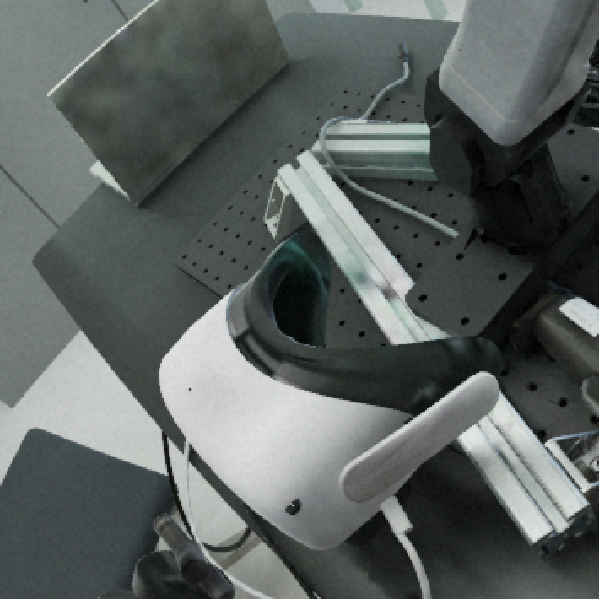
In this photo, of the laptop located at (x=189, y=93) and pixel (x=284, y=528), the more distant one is the laptop located at (x=189, y=93).
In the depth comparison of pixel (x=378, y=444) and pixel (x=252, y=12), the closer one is pixel (x=378, y=444).
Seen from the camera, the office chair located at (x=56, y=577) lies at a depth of 95.8 centimeters.
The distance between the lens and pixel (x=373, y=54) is 83.4 centimeters.
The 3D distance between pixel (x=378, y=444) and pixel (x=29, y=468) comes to 105.2 centimeters.
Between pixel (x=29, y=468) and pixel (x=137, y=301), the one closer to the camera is pixel (x=137, y=301).
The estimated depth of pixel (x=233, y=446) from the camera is 31.0 centimeters.
